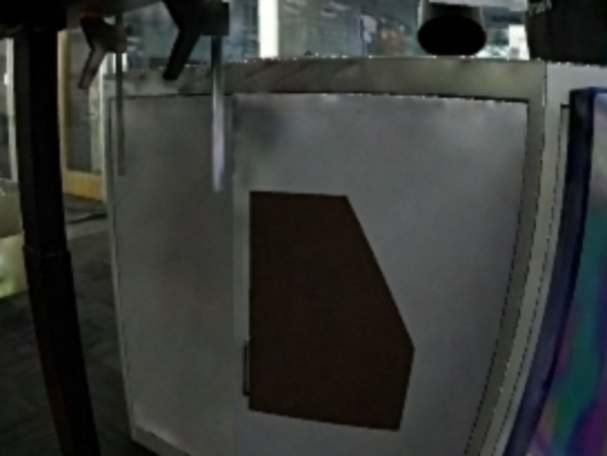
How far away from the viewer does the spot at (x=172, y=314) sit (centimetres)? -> 103.1 centimeters
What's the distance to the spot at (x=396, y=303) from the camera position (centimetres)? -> 70.4 centimeters
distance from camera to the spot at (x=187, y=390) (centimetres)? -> 106.5 centimeters
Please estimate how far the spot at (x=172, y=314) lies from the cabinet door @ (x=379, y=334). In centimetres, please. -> 52.2 centimeters
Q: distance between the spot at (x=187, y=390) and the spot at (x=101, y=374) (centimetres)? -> 69.9 centimeters
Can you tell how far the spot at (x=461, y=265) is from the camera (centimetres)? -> 67.0 centimeters
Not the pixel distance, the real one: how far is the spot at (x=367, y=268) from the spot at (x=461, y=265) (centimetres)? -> 14.2 centimeters
